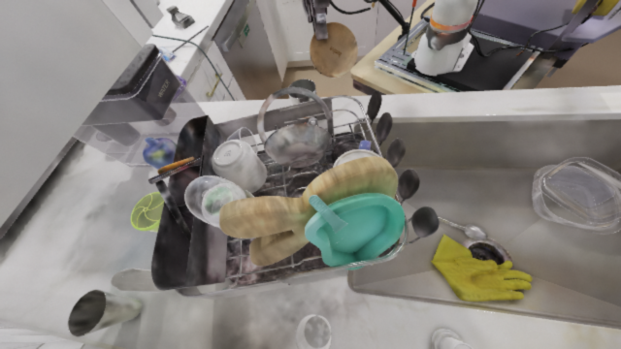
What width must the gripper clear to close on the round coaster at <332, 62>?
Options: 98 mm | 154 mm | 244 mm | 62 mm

98 mm

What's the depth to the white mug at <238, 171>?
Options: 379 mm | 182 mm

379 mm

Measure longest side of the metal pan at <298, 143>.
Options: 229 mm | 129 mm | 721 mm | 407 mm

129 mm

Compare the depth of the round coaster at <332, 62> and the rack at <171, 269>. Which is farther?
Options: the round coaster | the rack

the round coaster

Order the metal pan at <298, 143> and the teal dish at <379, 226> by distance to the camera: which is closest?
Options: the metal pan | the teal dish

the teal dish

